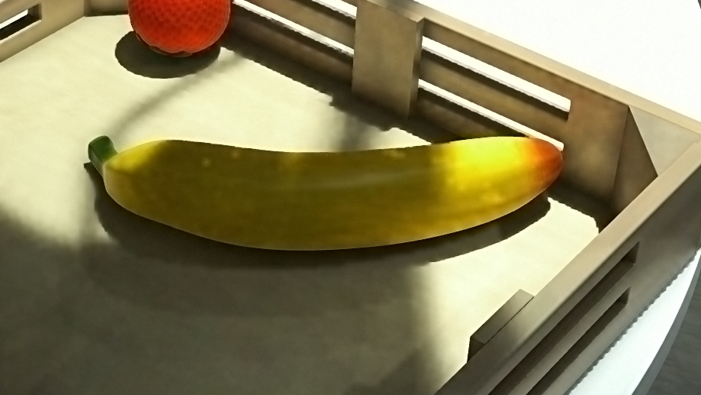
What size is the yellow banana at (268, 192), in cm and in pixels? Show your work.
Real span ≈ 16.2 cm
Edge pixels: (107, 192), (538, 194)
Span in pixels = √((538 - 107)² + (194 - 192)²) = 431 px
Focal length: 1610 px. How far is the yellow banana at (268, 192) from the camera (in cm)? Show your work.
Depth = focal length × real span / span in pixels = 1610 × 16.2 / 431 = 60.5 cm
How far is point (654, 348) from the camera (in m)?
0.59
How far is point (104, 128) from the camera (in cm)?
66.1
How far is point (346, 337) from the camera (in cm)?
57.1
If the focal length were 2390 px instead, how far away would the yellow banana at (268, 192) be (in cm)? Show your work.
Depth = focal length × real span / span in pixels = 2390 × 16.2 / 431 = 89.8 cm
